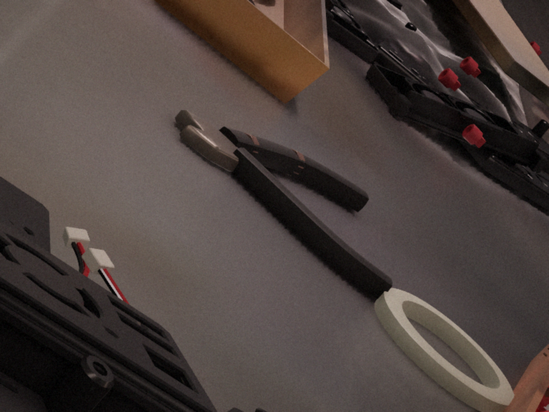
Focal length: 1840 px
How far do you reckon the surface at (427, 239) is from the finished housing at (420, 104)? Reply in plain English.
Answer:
27.5 cm or so.
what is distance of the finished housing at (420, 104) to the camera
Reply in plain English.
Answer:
131.7 cm from the camera.
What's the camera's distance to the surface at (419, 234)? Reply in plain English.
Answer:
About 105.3 cm from the camera.
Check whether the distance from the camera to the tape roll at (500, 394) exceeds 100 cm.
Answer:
No.
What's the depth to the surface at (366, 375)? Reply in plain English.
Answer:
That's 76.7 cm.
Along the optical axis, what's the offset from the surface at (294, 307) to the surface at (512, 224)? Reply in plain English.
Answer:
50.1 cm farther.
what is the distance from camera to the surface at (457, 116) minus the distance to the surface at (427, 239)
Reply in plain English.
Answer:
Around 27.7 cm deeper.
